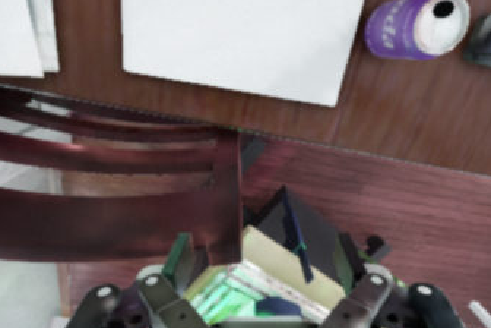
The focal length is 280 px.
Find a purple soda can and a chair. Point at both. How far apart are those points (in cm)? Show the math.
Purple soda can: pixel (425, 30), depth ~ 28.5 cm
Chair: pixel (21, 226), depth ~ 29.6 cm
Offset across the image ~ 46.3 cm
Depth offset = 29.6 - 28.5 = 1.1 cm
Distance = sqrt(offset across the image**2 + depth offset**2) = sqrt(46.3**2 + 1.1**2) = 46.3 cm
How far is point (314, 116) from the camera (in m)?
0.43
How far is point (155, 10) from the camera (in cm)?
35.1
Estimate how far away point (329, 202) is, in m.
1.40
